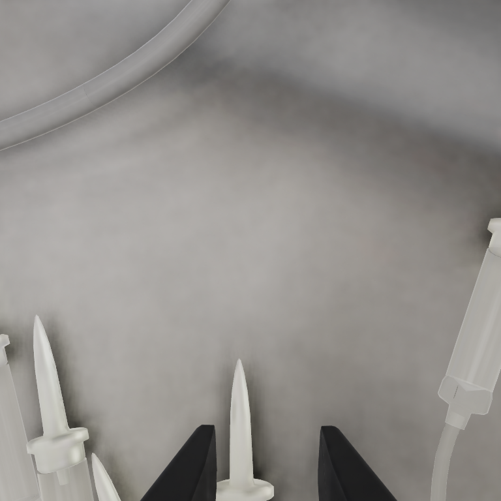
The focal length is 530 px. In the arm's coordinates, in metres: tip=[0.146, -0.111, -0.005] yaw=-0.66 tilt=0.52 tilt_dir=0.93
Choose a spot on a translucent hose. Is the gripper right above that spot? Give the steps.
Translucent hose: at (191, 23)
Spot straight below the gripper: (267, 415)
Offset right in the picture: about -0.016 m
Offset up in the picture: about 0.090 m
Picture right, in the arm's axes = (cos(yaw), sin(yaw)) = (cos(-0.66), sin(-0.66)) = (0.790, -0.613)
Picture up, in the arm's axes = (-sin(yaw), cos(yaw)) = (0.613, 0.790)
Move = offset right * picture right + offset up * picture up = -0.016 * (0.790, -0.613) + 0.090 * (0.613, 0.790) = (0.043, 0.081) m
Target = tip + move = (0.146, -0.111) + (0.043, 0.081) = (0.189, -0.030) m
Distance to move = sqrt(0.043^2 + 0.081^2) = 0.092 m
Lined up (within 0.02 m)? 0.092 >= 0.02, so no
